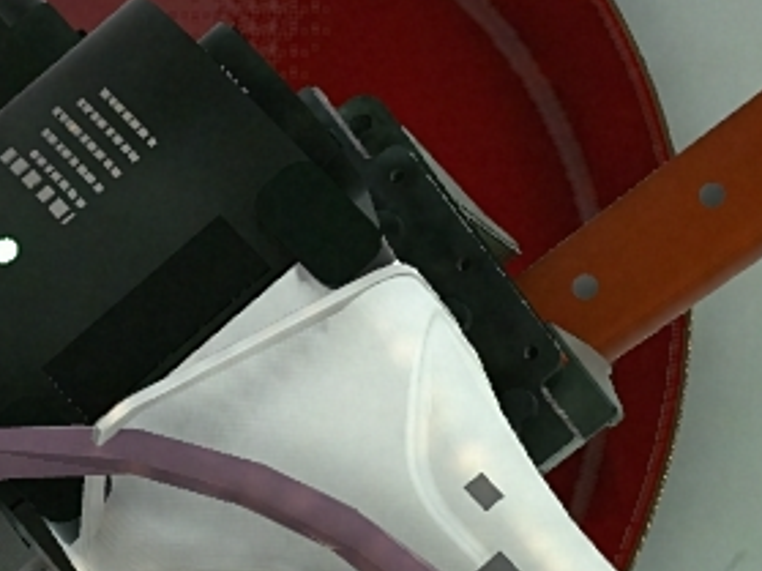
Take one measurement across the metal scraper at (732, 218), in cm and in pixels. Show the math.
True size ≈ 2.6 cm
Edges: (682, 150), (761, 256)
Apparent size = √((761 − 682)² + (256 − 150)²) = 132 px
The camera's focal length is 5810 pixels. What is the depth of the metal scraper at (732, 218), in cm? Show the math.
Distance = focal length × true size / apparent size = 5810 × 2.6 / 132 = 114.4 cm
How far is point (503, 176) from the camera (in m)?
1.293
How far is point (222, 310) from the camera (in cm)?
83.4
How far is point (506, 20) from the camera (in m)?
1.304
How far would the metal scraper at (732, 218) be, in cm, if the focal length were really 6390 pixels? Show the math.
Distance = focal length × true size / apparent size = 6390 × 2.6 / 132 = 125.9 cm
